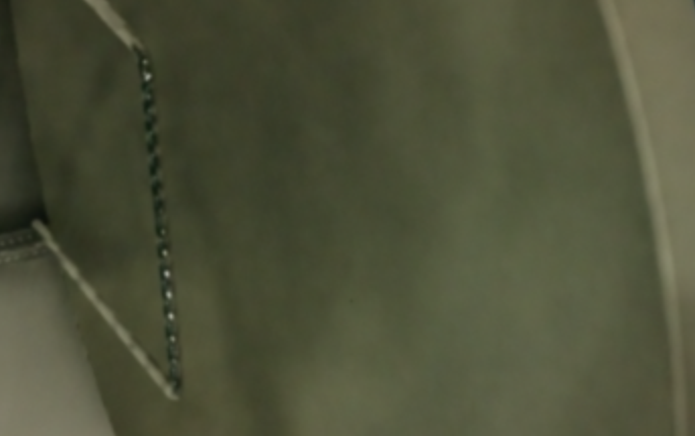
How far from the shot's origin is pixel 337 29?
197 mm

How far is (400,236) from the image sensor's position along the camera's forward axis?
0.195 meters

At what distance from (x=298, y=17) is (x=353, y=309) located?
0.051 meters

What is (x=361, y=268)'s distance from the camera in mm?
209

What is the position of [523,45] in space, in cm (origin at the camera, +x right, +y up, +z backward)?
(2.3, 2.2, -15.6)

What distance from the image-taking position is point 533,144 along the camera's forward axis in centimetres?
15.8

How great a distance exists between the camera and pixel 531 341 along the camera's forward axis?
16.9cm

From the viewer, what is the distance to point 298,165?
8.69 inches

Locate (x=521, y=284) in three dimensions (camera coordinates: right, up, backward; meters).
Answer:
(0.024, -0.009, -0.168)

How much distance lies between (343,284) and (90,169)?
8.6 centimetres

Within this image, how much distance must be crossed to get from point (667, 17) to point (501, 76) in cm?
5.4

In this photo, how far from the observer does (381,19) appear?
0.185 metres

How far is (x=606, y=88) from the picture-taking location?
143 millimetres

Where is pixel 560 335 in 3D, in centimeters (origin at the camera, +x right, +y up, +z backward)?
(2.9, -1.6, -16.3)

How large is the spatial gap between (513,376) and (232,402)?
0.106m

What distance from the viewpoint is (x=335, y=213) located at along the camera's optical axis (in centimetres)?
21.3
